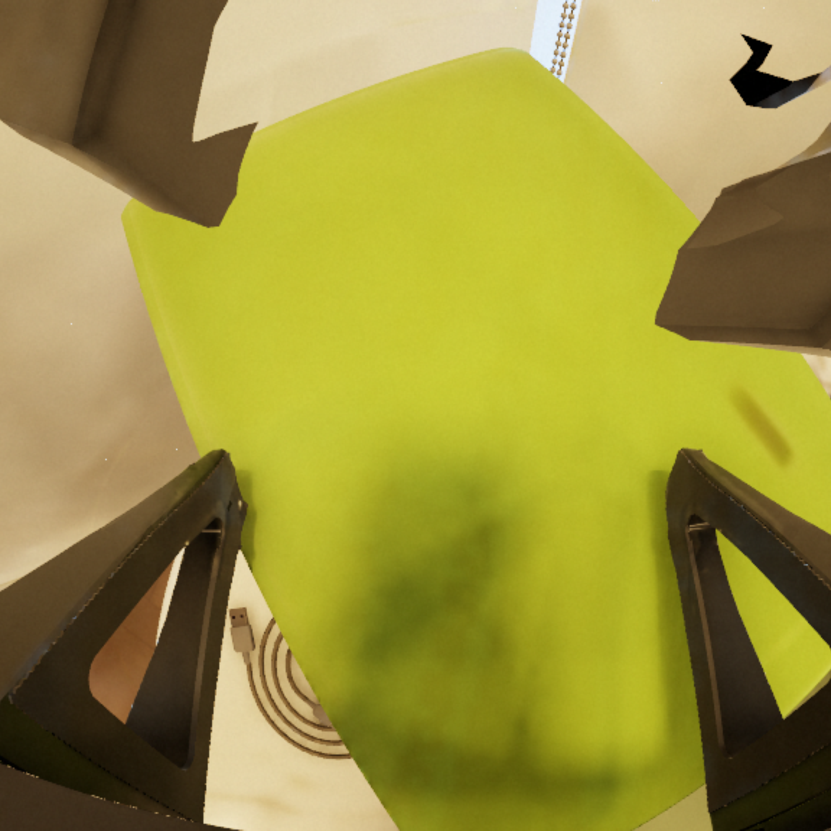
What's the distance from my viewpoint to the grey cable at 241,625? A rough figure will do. 34 centimetres.
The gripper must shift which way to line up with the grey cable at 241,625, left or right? Left.
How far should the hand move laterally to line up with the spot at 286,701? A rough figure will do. Left: 10 centimetres.
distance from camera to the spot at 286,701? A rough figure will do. 32 centimetres.
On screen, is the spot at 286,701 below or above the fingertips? Below.
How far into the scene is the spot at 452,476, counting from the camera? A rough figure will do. 12 centimetres.
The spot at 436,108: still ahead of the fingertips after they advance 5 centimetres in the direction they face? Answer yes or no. Yes.
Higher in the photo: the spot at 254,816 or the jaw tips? The jaw tips.
